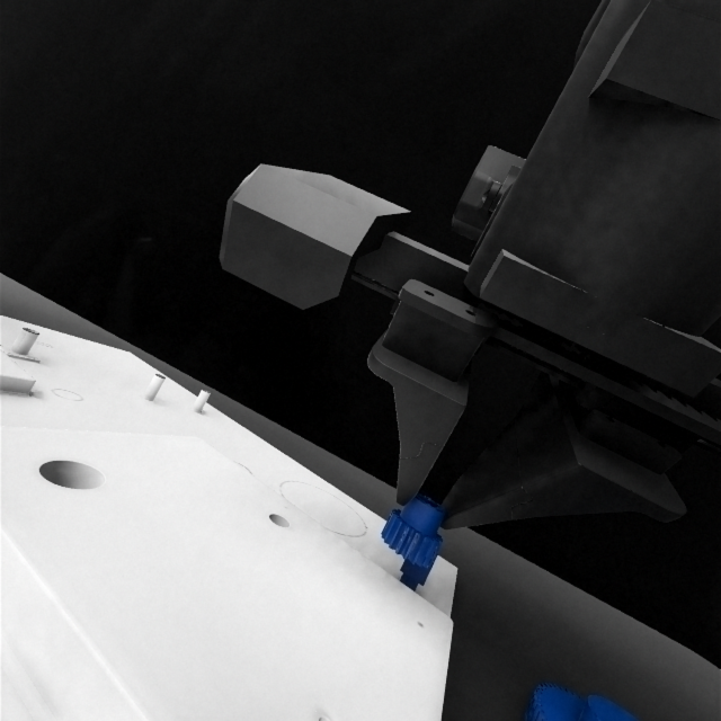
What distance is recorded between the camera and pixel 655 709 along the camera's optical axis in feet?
0.634

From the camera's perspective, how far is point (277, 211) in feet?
0.277

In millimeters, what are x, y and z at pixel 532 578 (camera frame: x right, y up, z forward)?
(163, -206, 328)

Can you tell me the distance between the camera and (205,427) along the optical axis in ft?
0.853

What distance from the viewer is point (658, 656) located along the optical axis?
11.37 inches

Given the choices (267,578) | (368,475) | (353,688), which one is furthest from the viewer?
(368,475)

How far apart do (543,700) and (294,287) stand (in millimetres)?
177

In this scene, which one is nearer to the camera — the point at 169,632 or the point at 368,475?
the point at 169,632

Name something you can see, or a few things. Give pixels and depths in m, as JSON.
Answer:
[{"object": "small blue gear", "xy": [420, 530], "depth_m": 0.132}]

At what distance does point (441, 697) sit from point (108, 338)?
0.489 m

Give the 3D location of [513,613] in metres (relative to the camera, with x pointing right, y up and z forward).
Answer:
(0.099, -0.164, 0.225)

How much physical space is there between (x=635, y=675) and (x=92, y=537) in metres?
0.326

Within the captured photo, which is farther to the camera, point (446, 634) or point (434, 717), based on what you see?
point (446, 634)

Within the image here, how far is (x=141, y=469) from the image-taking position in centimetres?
12.8

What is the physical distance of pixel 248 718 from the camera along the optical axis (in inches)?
2.48

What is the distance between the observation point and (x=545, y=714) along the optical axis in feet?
0.407

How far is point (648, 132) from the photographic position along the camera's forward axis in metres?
0.061
